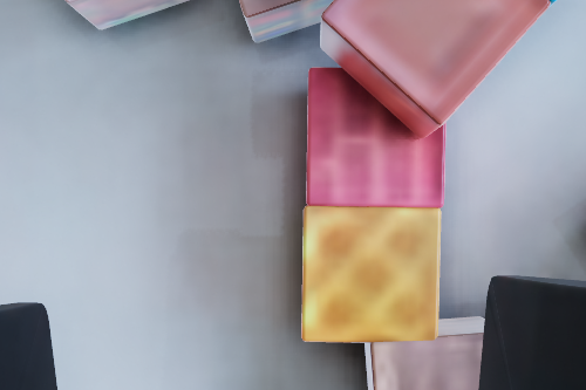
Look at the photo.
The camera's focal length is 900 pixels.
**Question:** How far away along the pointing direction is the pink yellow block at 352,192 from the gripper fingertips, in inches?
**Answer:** 2.0 in

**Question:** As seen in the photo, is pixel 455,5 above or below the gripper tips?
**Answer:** Above

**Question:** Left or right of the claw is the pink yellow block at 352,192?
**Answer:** Right

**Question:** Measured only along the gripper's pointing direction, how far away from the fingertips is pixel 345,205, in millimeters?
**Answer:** 52 mm

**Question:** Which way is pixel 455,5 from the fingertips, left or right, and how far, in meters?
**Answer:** Right 0.022 m

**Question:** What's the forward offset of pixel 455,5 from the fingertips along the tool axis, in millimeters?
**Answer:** 40 mm

